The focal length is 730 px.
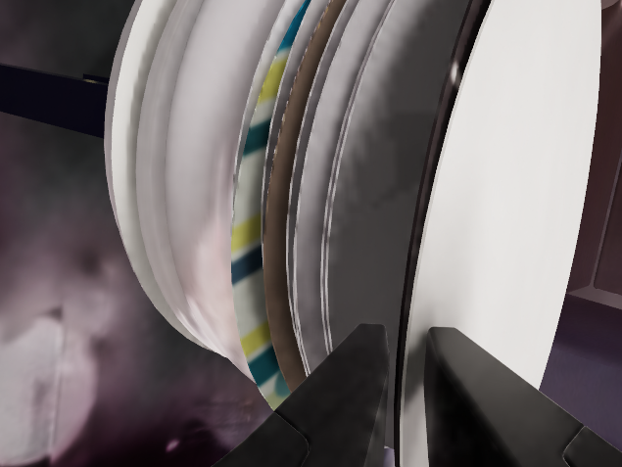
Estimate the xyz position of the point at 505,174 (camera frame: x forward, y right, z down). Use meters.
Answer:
(0.132, 0.036, -0.011)

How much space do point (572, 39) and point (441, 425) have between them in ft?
0.341

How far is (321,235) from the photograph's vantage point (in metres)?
0.137

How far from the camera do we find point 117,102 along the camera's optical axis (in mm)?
158

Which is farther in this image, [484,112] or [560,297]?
[560,297]

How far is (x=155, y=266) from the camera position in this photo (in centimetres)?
17.4

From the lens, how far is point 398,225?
14.8cm

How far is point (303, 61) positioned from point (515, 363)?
0.090 metres

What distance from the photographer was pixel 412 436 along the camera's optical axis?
0.372ft

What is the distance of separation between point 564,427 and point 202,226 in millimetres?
93

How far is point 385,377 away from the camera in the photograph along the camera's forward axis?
8.8cm

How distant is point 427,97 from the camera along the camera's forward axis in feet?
0.477

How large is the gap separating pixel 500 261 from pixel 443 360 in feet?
0.173

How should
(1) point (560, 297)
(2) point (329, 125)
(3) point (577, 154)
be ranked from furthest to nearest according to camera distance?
1. (1) point (560, 297)
2. (3) point (577, 154)
3. (2) point (329, 125)

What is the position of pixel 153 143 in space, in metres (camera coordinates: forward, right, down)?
(0.158, -0.034, -0.019)

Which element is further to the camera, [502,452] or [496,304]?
[496,304]

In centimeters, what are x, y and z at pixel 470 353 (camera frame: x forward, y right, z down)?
(9.6, 2.1, 1.6)

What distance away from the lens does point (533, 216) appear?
0.160 meters

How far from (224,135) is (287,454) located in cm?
8.9

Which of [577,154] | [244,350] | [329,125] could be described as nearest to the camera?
[329,125]

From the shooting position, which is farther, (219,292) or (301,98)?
(219,292)

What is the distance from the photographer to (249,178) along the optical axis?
141 mm

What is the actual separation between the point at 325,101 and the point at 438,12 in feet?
0.105
